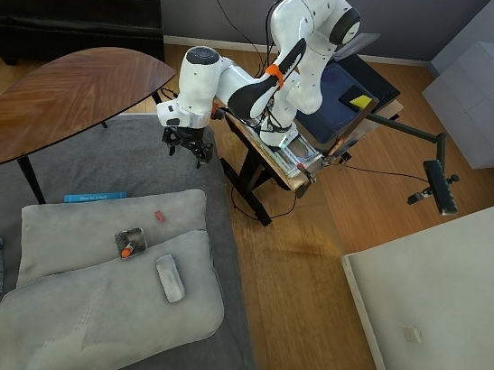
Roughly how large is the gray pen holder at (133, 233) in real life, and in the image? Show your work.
True size: about 10.0 cm
Edge pixels: (126, 230), (134, 255)
Size in the image = sqrt((134 - 126)^2 + (255 - 230)^2) = 26 px
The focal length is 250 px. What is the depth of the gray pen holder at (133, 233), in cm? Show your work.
Depth = focal length * true size / size in the image = 250 * 10.0 / 26 = 96.2 cm
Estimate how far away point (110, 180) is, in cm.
131.5
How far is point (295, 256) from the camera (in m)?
1.877
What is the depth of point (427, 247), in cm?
126.6
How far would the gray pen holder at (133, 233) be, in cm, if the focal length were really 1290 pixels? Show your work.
Depth = focal length * true size / size in the image = 1290 * 10.0 / 26 = 496.2 cm
